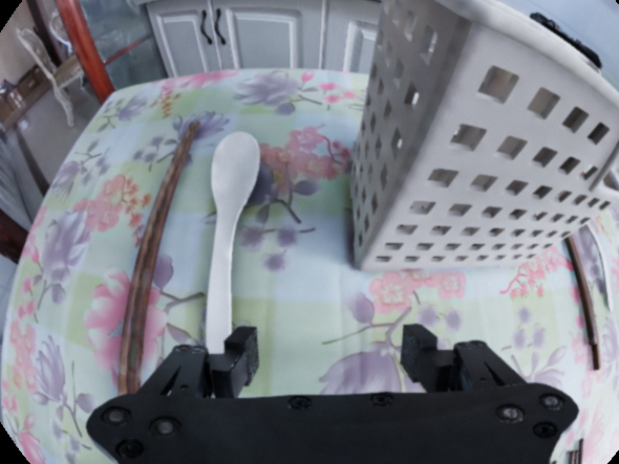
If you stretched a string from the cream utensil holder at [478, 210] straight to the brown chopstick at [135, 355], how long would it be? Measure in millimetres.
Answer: 204 mm.
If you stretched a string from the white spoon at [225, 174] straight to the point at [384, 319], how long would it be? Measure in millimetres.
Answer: 154 mm.
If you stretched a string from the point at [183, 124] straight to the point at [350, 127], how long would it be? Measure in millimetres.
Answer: 172 mm.
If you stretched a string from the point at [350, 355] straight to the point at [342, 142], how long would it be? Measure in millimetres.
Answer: 171 mm.
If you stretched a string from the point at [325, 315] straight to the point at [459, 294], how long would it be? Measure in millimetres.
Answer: 94 mm.
